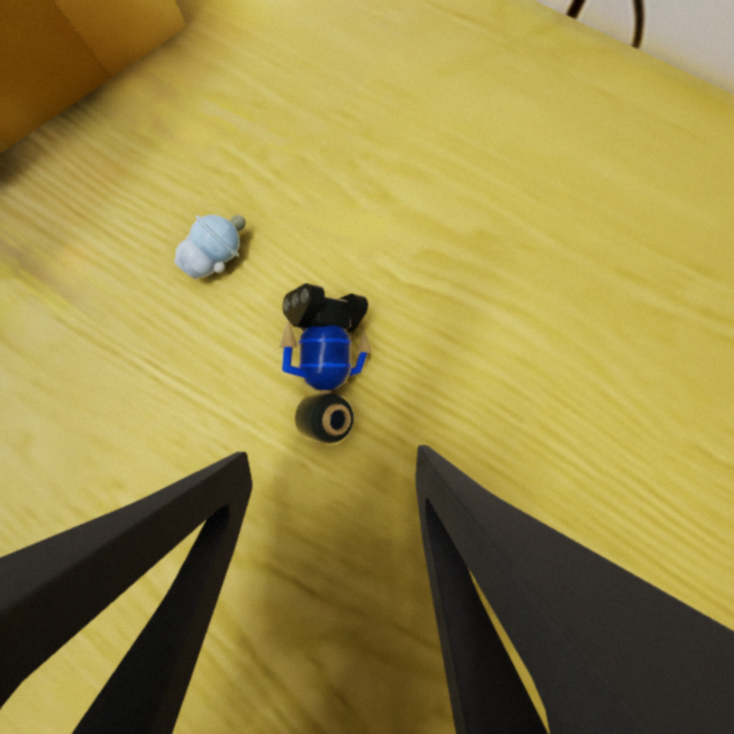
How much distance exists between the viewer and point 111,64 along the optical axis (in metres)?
0.161

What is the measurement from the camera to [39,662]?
0.035 metres

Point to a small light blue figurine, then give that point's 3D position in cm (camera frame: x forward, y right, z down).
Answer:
(204, 244), at (12.9, -7.2, -5.4)

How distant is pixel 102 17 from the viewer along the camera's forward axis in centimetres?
14.8

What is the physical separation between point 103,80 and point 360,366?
0.716 feet

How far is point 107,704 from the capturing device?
0.177 feet

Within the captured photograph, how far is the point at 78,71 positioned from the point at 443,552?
0.910 ft

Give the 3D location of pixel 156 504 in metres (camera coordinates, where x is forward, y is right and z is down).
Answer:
(0.055, -0.039, 0.026)

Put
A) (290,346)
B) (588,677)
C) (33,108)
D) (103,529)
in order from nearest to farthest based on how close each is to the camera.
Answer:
(588,677) < (103,529) < (290,346) < (33,108)

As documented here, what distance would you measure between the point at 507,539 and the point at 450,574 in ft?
0.115

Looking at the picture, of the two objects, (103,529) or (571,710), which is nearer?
(571,710)

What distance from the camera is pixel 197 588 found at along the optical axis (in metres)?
0.066

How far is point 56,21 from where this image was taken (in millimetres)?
139

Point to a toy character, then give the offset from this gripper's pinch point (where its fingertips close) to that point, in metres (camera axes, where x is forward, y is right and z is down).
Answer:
[314, 420], offset (0.020, -0.009, -0.011)

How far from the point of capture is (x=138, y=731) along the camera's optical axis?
0.052 meters

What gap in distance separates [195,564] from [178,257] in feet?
0.401

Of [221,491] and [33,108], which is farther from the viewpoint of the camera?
[33,108]

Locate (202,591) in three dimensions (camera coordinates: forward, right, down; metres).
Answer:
(0.066, -0.037, 0.051)

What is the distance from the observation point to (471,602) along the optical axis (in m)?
0.062
